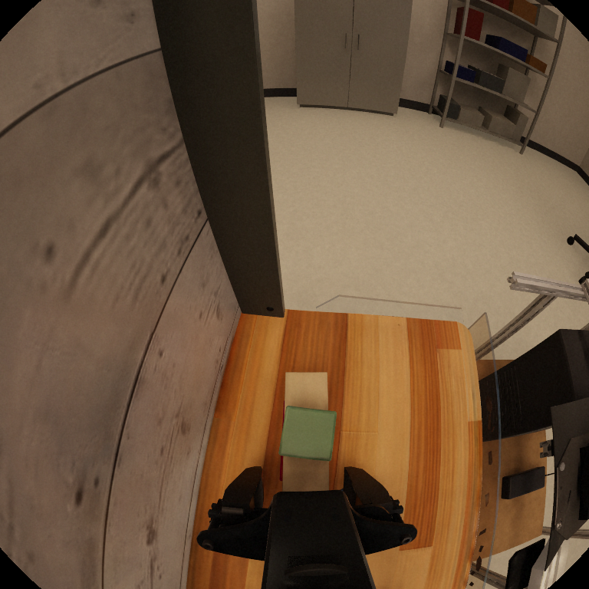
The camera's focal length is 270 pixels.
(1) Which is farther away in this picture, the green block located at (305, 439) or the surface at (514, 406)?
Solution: The surface at (514, 406)
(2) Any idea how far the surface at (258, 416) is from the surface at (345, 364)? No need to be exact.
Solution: Around 3 inches
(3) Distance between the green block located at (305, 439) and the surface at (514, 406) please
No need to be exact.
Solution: Around 21 inches
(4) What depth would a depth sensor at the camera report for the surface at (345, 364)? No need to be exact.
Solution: Around 9 inches
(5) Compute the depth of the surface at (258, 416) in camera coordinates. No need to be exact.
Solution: Around 8 inches
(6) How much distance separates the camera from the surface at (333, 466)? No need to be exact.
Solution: Around 7 inches
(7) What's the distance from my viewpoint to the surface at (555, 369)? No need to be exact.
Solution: Around 11 inches
